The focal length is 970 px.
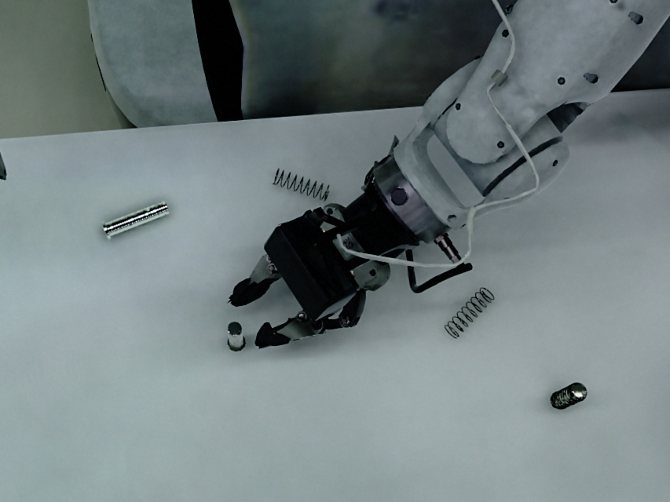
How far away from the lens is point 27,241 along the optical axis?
2.790 feet

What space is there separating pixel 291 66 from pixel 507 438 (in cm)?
38.2

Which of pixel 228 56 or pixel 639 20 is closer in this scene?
pixel 639 20

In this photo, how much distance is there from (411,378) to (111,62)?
2.423ft

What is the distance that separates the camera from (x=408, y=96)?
0.945 m

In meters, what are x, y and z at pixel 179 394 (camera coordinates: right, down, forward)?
(-0.131, 0.121, 0.822)

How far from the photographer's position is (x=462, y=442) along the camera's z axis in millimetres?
826

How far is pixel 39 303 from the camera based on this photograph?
0.835 m

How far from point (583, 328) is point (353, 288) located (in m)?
0.288

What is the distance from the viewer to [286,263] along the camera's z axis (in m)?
0.674

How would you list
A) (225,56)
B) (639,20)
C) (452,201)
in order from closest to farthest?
(639,20) < (452,201) < (225,56)

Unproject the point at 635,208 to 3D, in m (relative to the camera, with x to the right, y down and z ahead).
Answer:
(0.280, -0.040, 0.900)

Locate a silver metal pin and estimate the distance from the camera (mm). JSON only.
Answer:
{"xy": [236, 343], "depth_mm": 810}

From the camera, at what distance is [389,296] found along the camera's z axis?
859 millimetres

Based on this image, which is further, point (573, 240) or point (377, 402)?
point (573, 240)

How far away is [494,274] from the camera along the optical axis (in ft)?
2.860

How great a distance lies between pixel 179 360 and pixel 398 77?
0.336 m

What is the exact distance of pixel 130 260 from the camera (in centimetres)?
85.2
